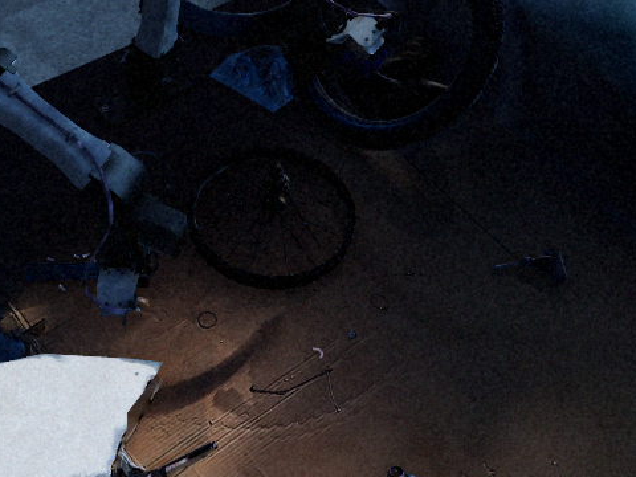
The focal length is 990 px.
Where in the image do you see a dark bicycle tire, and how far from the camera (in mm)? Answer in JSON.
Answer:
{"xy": [313, 94], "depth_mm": 1866}

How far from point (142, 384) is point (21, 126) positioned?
16.53 inches

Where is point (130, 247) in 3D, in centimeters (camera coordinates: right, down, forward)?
(-28.0, 1.3, 146.3)

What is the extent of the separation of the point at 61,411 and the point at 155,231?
11.50 inches

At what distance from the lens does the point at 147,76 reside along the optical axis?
5.781 ft

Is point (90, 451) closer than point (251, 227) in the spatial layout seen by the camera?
Yes

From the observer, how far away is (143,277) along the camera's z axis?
1500mm

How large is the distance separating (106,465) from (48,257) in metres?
0.42

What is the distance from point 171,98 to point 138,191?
1.609 feet

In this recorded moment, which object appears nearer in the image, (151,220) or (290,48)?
(151,220)

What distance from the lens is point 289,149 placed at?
1801 millimetres

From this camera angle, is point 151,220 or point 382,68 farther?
point 382,68

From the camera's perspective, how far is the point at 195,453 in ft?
4.77

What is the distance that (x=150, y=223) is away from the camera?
4.572 ft

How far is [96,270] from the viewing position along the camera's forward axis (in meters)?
1.61

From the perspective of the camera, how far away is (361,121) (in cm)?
181.9

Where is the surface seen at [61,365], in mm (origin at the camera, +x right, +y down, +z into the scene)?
(-387, 191, 1476)

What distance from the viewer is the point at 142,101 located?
1.83 m

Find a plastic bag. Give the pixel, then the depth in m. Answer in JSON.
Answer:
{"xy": [252, 80], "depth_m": 1.900}
